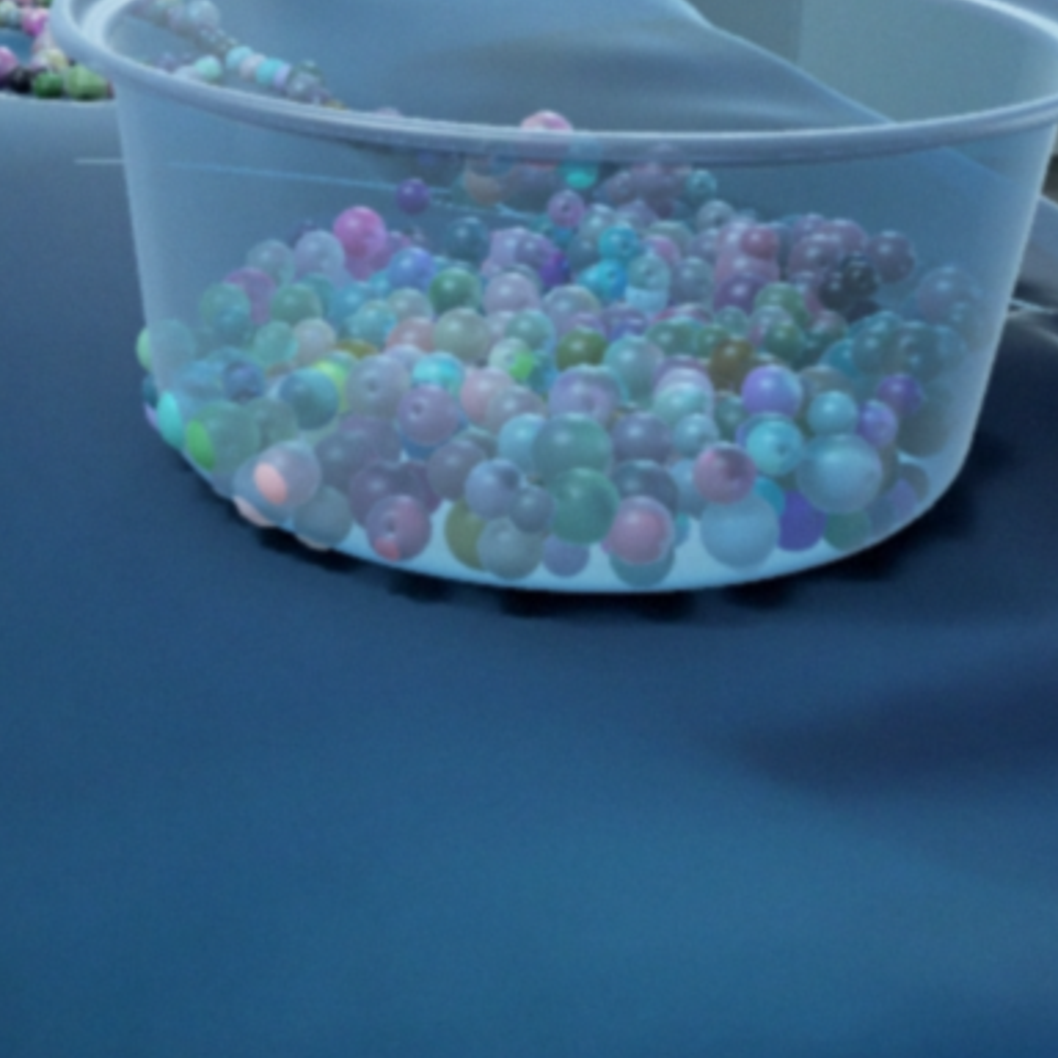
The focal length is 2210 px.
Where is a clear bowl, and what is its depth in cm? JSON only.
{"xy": [263, 119], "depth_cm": 24.3}
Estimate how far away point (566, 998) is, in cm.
19.7
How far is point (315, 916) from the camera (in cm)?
21.3
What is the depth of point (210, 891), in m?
0.22
